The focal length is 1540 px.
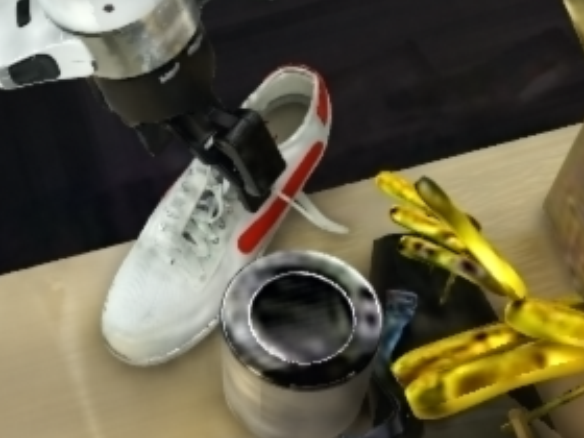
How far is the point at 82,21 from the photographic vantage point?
2.839 feet

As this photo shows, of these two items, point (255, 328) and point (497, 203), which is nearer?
point (255, 328)

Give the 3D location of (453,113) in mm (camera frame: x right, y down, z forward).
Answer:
(222, -145, 2124)

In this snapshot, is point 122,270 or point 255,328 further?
point 122,270

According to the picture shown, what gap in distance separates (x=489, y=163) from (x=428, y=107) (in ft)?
3.20

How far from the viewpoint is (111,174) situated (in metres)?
2.07

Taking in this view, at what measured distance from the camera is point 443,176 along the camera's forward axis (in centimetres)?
115.2

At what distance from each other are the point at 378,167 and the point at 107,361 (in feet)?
3.43

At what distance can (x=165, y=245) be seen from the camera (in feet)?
3.51

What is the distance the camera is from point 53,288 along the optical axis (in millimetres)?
1109

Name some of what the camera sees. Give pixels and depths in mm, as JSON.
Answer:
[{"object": "yellow spotted rod", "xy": [520, 361], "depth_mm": 890}, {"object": "hollow metallic cylinder", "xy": [334, 326], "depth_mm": 944}, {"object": "silver cylinder", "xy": [293, 422], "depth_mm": 1004}]

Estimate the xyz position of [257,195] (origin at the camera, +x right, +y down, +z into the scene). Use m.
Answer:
(-0.022, -0.015, 0.991)

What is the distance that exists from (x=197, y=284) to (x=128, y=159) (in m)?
1.03

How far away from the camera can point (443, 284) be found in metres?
1.09

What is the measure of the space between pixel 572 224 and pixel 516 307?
0.21 metres

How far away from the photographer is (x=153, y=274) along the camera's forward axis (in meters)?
1.07

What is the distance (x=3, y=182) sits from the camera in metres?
2.06
